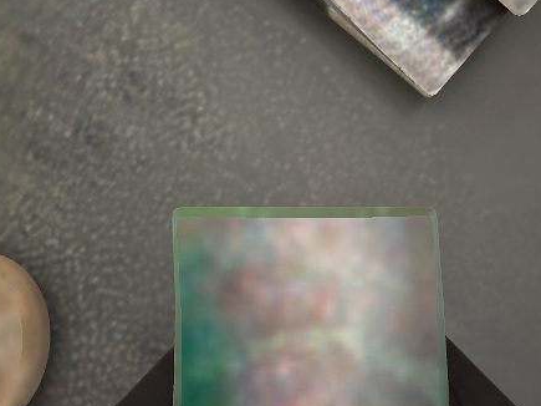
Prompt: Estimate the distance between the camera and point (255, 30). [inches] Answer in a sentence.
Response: It's roughly 10.1 in from the lens.

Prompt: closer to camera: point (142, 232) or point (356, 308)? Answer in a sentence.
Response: Point (356, 308) is the nearer one.

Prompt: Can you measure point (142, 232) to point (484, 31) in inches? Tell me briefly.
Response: Roughly 6.3 in in a straight line.

